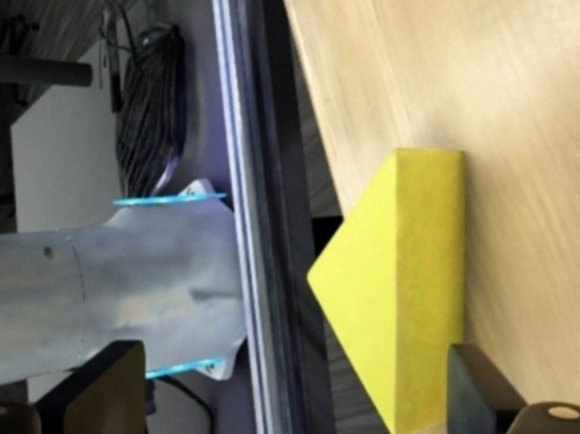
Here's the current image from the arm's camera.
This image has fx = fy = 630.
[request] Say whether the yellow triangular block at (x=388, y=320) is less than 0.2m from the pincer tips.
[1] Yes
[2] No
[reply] 1
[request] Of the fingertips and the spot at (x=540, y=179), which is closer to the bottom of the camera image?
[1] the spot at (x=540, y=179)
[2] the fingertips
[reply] 2
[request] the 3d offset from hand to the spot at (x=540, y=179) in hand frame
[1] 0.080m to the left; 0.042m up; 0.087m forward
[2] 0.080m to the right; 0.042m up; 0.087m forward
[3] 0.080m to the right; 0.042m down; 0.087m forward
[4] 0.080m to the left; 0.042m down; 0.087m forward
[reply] 2
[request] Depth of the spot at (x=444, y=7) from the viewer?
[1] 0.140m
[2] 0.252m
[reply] 2
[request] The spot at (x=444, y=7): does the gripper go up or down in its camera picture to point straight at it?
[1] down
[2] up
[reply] 2
